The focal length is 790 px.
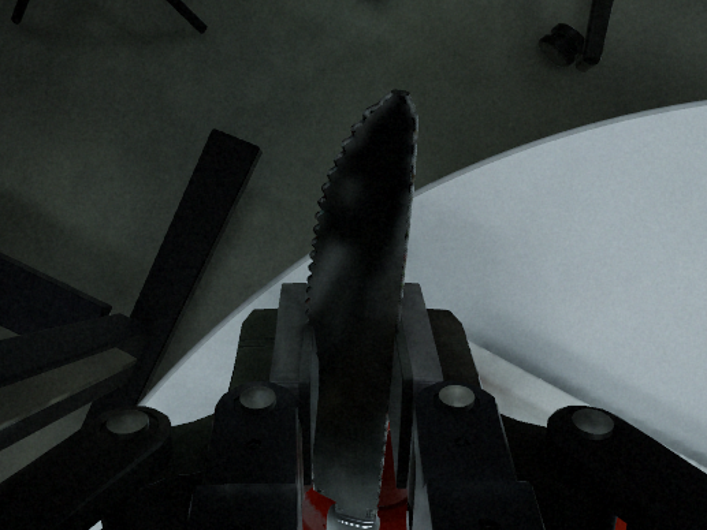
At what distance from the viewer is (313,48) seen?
1.12 m

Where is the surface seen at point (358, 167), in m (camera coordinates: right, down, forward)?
(0.001, -0.014, 0.111)

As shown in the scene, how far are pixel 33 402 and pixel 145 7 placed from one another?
0.88 meters

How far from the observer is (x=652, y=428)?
38.8 cm

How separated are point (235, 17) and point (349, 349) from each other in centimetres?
106.0

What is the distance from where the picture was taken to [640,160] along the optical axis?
0.39m

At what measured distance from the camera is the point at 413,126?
0.10 metres

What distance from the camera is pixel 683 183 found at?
1.273 ft

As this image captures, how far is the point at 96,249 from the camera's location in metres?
1.12

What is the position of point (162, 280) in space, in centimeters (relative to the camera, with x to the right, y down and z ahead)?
(-25.0, 2.1, 102.0)

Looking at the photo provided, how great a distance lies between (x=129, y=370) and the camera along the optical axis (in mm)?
993

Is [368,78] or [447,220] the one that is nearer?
[447,220]

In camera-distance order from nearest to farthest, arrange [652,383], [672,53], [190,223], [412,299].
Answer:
[412,299]
[652,383]
[190,223]
[672,53]

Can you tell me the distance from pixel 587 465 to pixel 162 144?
1082 millimetres

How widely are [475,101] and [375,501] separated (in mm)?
995

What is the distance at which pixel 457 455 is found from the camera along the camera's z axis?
104 millimetres

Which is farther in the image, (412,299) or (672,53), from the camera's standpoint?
(672,53)

